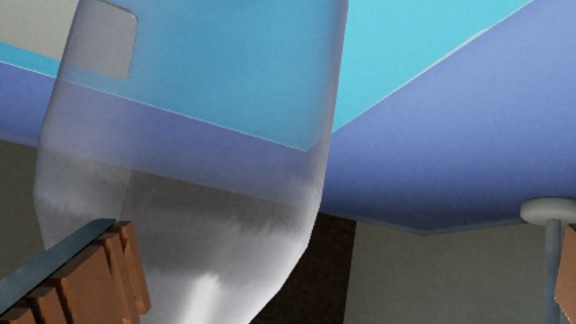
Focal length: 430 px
The point at [392, 79] sits 23 cm from the camera.
The point at [338, 290] and the point at [320, 216] are 16 cm apart.
The point at [320, 216] is at a depth of 91 cm.
The camera is separated from the point at [106, 309] by 6 cm.
The point at [290, 313] has a depth from the camera of 84 cm.
